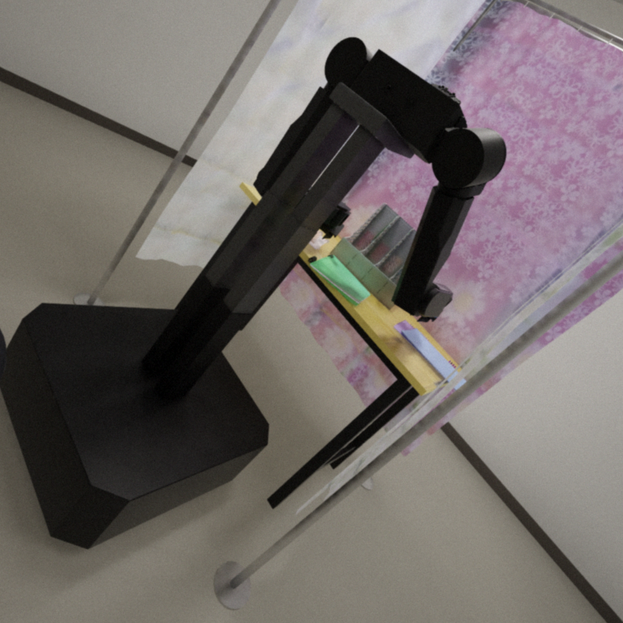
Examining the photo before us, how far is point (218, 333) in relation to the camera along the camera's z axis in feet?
3.36

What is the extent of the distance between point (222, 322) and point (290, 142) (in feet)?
1.71

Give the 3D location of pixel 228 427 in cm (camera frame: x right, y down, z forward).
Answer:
(-25.1, 35.3, 120.0)

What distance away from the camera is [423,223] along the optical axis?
3.038 ft

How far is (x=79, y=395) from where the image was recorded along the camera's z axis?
0.95 m

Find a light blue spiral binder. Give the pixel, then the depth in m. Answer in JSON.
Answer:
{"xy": [435, 359], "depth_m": 1.389}

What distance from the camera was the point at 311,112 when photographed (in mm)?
1018

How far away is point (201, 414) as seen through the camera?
1169mm

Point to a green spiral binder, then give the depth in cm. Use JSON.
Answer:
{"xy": [329, 263], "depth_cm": 139.3}

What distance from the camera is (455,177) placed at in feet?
2.74

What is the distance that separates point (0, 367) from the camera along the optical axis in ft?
2.20

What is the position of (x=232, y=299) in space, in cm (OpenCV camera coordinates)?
(-19.9, -3.2, 99.1)

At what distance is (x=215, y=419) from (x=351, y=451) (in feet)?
2.64

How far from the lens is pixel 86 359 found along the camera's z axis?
1043 mm

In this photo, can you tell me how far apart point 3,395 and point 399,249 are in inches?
57.35

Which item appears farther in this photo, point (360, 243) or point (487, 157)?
point (360, 243)

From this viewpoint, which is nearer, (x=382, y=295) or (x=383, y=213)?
(x=382, y=295)

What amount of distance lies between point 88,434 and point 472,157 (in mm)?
1032

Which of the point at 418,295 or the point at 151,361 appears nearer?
the point at 418,295
